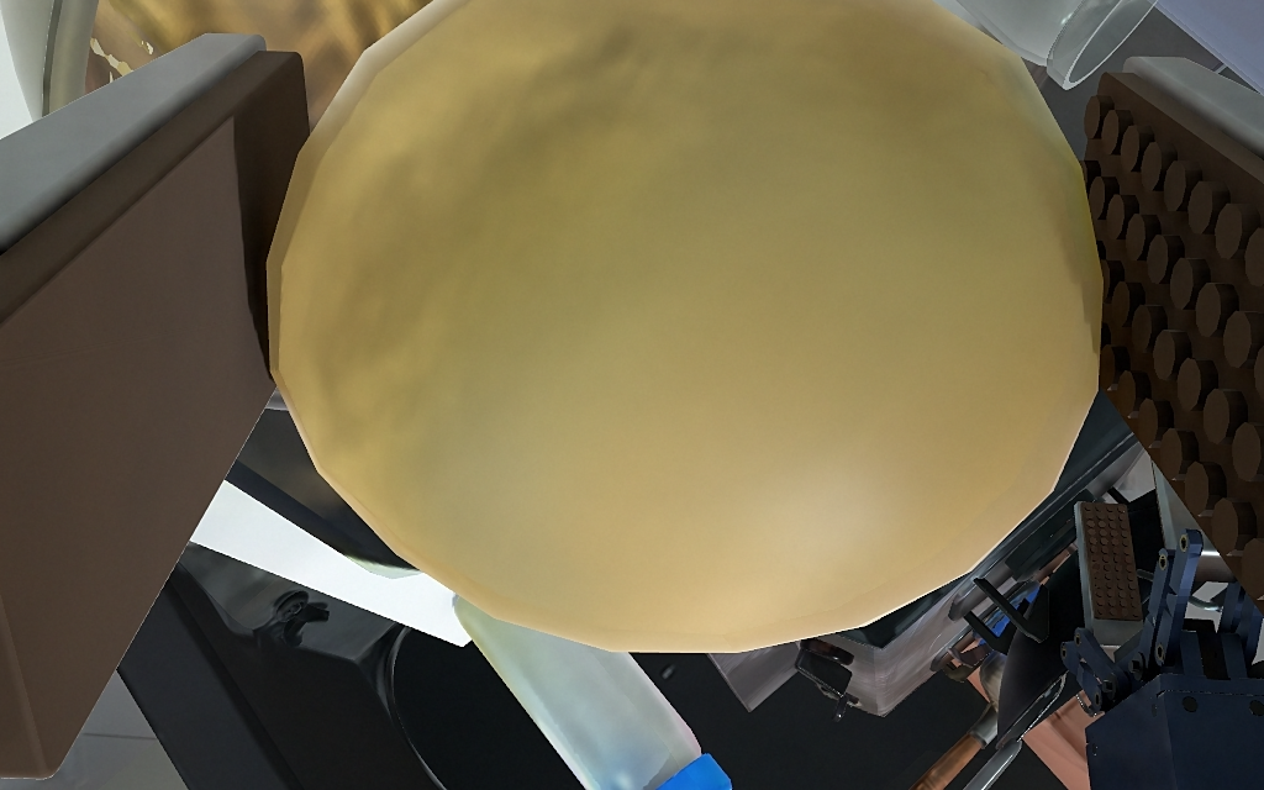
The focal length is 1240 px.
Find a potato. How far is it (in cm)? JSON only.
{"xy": [523, 310], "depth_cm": 6.8}
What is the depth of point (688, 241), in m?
0.067
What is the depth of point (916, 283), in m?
0.070
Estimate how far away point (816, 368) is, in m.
0.070
